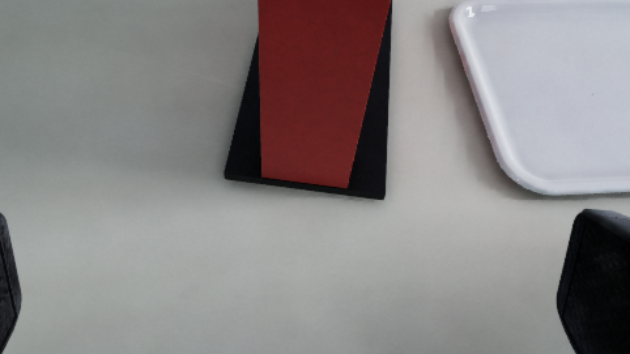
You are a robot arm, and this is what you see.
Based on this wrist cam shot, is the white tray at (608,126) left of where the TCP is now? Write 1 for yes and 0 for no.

0

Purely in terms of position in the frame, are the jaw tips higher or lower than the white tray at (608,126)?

lower

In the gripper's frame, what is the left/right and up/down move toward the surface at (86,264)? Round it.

left by 0.13 metres, down by 0.14 metres

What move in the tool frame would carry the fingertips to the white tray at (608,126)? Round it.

right by 0.24 metres, down by 0.09 metres, forward by 0.30 metres

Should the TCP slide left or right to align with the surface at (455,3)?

right

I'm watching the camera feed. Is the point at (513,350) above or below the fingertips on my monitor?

below

